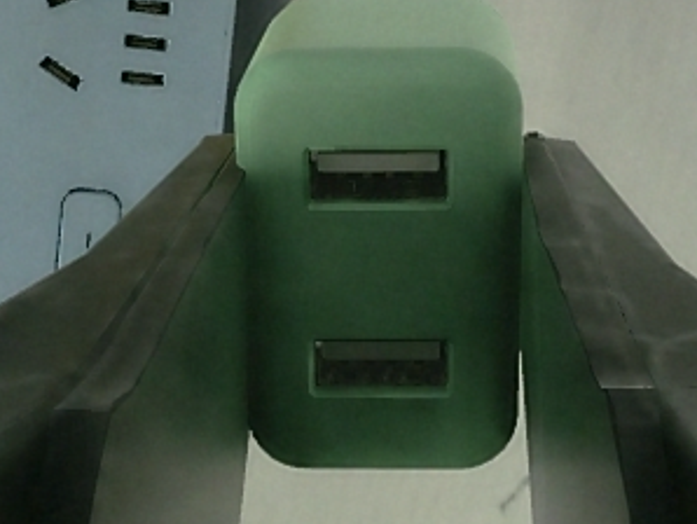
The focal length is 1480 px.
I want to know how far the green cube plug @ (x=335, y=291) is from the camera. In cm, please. 13.4cm
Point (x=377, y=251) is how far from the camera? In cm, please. 13.3cm
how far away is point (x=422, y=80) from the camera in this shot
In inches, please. 5.1in
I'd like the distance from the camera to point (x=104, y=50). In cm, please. 26.0cm
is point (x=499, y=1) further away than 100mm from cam yes
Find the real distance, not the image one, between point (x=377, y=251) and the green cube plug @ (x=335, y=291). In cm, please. 0.5cm
